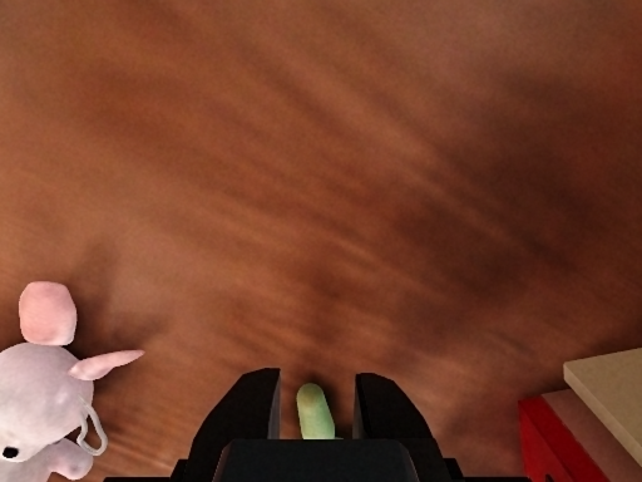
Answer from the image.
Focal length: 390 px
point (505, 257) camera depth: 5.4 in.
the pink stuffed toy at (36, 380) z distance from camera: 4.9 in.
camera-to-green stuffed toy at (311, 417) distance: 5.6 in.
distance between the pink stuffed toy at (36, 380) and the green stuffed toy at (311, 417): 3.6 in.
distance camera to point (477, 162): 5.0 in.
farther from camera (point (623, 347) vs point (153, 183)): Point (623, 347).
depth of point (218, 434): 3.7 in.
